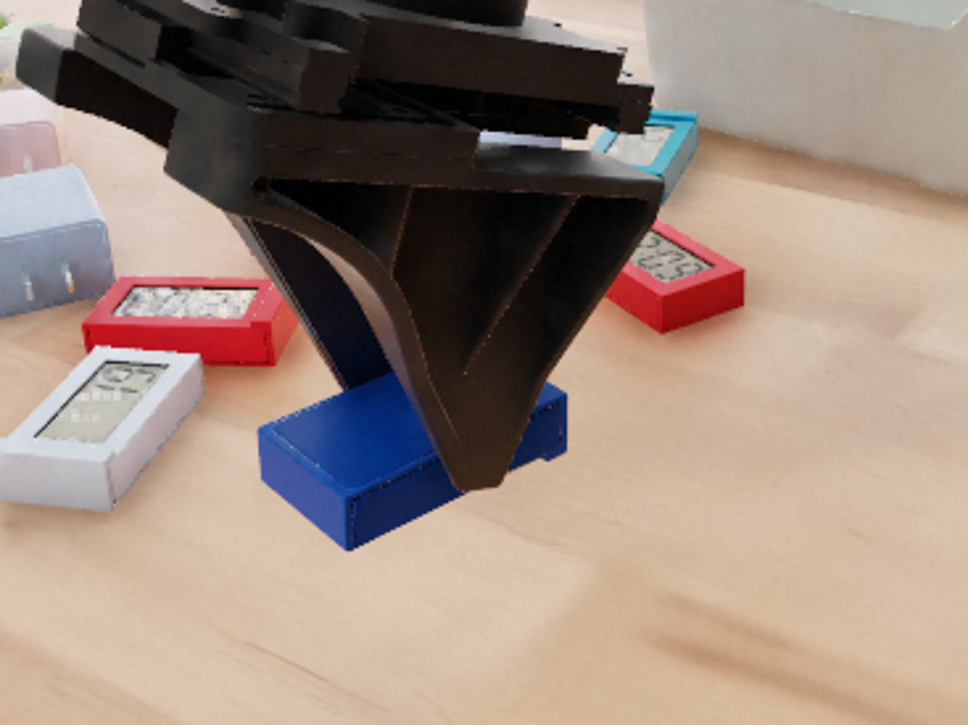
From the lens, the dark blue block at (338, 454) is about 12.7 inches away.
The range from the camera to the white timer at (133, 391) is 17.4 inches.
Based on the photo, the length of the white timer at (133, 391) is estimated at 2.5 inches.
